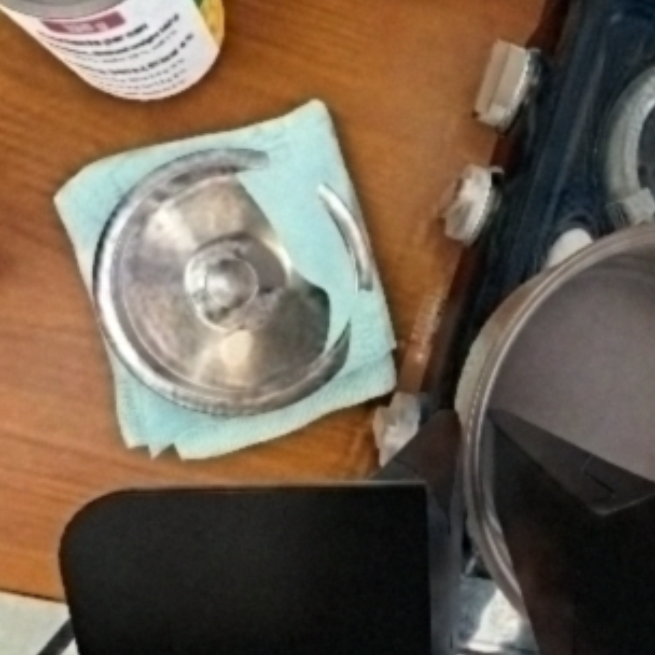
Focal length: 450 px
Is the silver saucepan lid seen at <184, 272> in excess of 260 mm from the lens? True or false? False.
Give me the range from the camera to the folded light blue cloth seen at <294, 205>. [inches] The folded light blue cloth seen at <294, 205> sits about 6.8 in away.
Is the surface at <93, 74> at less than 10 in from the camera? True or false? True.
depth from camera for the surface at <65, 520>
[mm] About 208 mm from the camera.
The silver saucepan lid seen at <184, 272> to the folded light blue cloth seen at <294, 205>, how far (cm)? My estimate is 4.7 cm.
